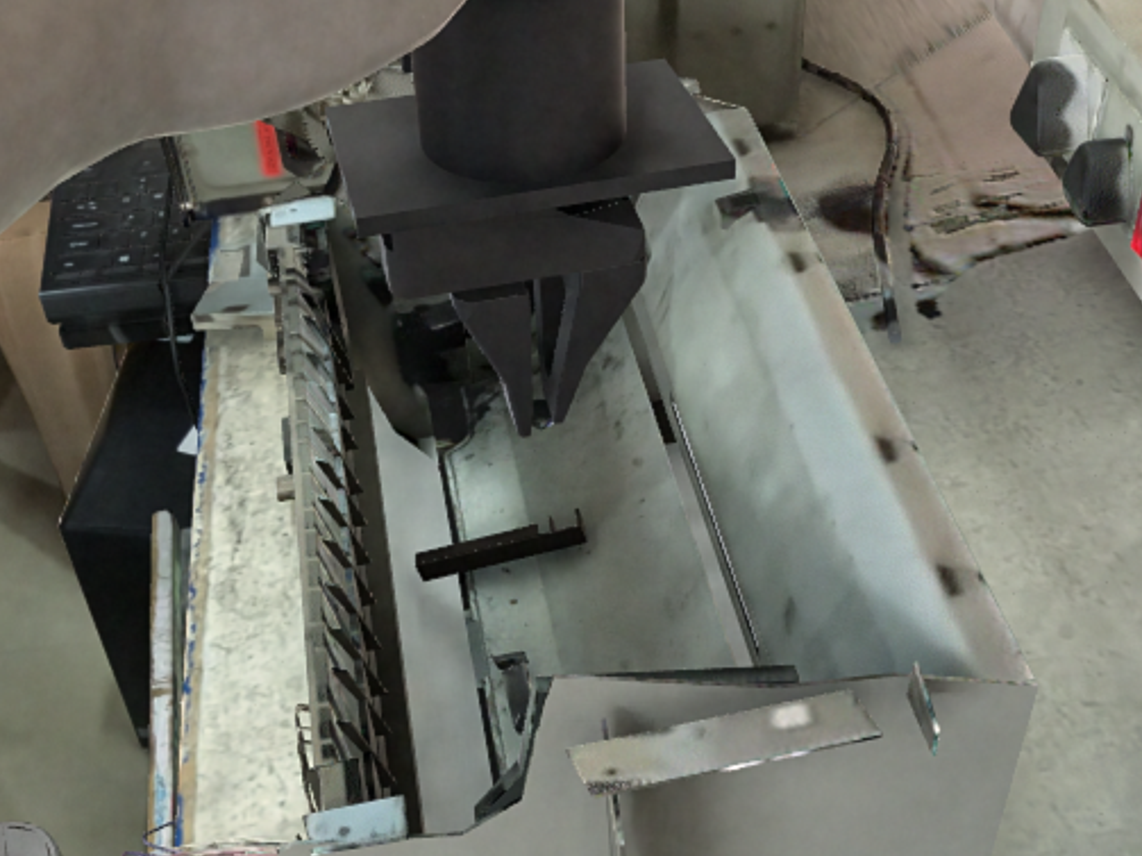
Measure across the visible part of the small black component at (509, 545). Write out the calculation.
True size ≈ 6.5 cm
Endpoints: (418, 570), (585, 525)
Size in the image = √((585 - 418)² + (570 - 525)²) = 173 px
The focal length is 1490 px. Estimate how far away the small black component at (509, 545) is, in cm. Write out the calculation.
Distance = focal length × true size / size in the image = 1490 × 6.5 / 173 = 56.0 cm
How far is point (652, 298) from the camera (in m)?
0.565
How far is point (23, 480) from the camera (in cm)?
185.7
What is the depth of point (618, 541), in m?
0.546
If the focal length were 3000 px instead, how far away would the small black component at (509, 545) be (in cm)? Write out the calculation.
Distance = focal length × true size / size in the image = 3000 × 6.5 / 173 = 112.7 cm
